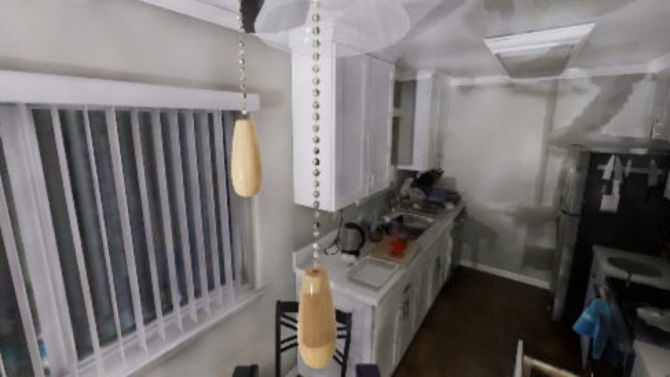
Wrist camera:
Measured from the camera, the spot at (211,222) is 1.47m away.
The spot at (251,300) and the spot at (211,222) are 0.54m apart.
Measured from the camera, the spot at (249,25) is 0.60m away.
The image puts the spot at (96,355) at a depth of 1.09m.
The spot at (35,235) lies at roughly 0.96m from the camera.
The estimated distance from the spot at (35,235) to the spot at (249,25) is 1.08m.
